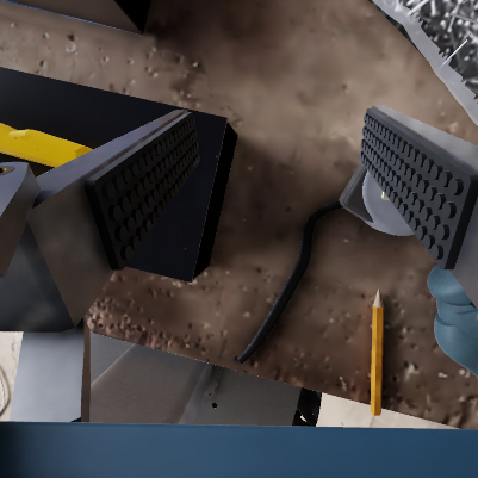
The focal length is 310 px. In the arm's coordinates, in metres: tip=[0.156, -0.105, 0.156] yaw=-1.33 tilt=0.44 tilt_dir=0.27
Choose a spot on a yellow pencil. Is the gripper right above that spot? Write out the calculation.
Yellow pencil: at (376, 388)
Spot straight below the gripper: (280, 162)
Error right in the picture ≈ 0.064 m
Error up in the picture ≈ -0.155 m
Picture right, in the arm's axes = (cos(yaw), sin(yaw)) = (cos(-1.33), sin(-1.33)) = (0.238, -0.971)
Picture up, in the arm's axes = (-sin(yaw), cos(yaw)) = (0.971, 0.238)
Move = error right · picture right + error up · picture up = 0.064 · (0.238, -0.971) + (-0.155) · (0.971, 0.238) = (-0.135, -0.099) m
Goal = tip + move = (0.156, -0.105) + (-0.135, -0.099) = (0.021, -0.204) m
Length of the move = √((-0.135)² + (-0.099)²) = 0.167 m
Lined up (within 0.02 m)? 0.167 ≥ 0.02, so no
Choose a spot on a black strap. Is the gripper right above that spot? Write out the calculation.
Black strap: at (286, 293)
Spot straight below the gripper: (280, 162)
Error right in the picture ≈ 0.004 m
Error up in the picture ≈ -0.090 m
Picture right, in the arm's axes = (cos(yaw), sin(yaw)) = (cos(-1.33), sin(-1.33)) = (0.238, -0.971)
Picture up, in the arm's axes = (-sin(yaw), cos(yaw)) = (0.971, 0.238)
Move = error right · picture right + error up · picture up = 0.004 · (0.238, -0.971) + (-0.090) · (0.971, 0.238) = (-0.086, -0.025) m
Goal = tip + move = (0.156, -0.105) + (-0.086, -0.025) = (0.070, -0.130) m
Length of the move = √((-0.086)² + (-0.025)²) = 0.090 m
Lined up (within 0.02 m)? 0.090 ≥ 0.02, so no
